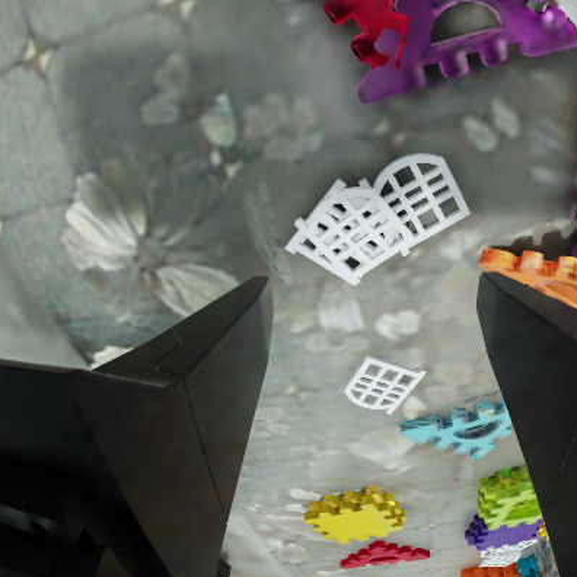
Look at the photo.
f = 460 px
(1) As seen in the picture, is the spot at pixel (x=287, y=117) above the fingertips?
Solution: yep
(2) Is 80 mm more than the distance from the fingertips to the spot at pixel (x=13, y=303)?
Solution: nope
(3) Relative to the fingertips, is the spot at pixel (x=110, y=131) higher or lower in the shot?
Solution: higher
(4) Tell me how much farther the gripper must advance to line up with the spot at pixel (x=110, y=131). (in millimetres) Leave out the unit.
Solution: 49
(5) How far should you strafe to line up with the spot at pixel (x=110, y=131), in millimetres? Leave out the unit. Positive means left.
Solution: +89
